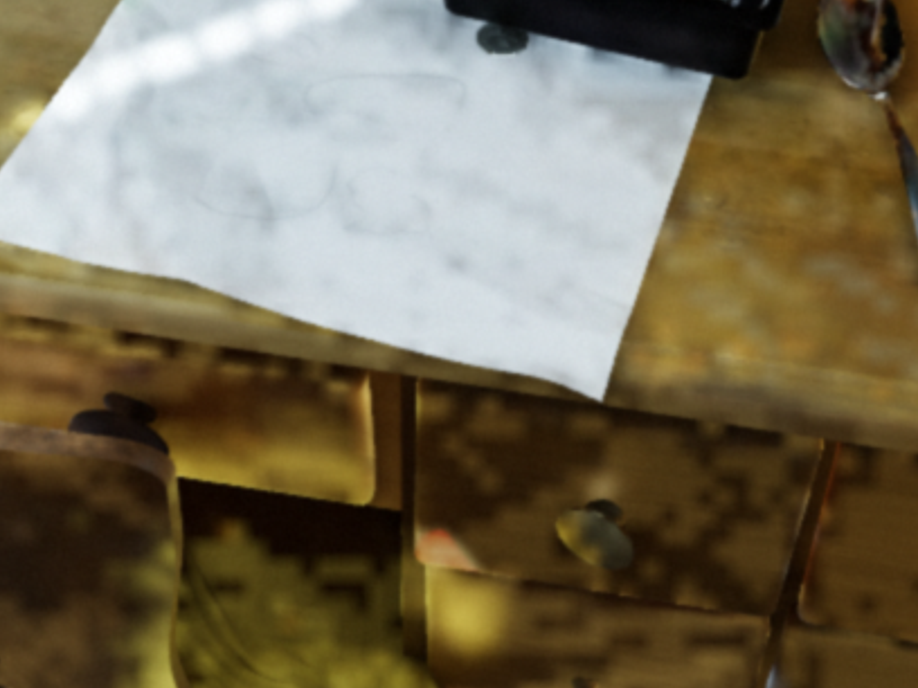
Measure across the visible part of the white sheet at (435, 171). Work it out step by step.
Actual size ≈ 27.7 cm
Edges: (71, 74), (659, 231)
Size in the image = √((659 - 71)² + (231 - 74)²) = 609 px
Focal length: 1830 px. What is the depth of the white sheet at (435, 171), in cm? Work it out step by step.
Distance = focal length × actual size / size in the image = 1830 × 27.7 / 609 = 83.2 cm
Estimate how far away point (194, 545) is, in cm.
100.7
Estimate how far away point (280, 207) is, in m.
0.780
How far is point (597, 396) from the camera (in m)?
0.719
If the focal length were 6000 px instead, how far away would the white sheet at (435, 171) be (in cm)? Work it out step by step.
Distance = focal length × actual size / size in the image = 6000 × 27.7 / 609 = 272.9 cm
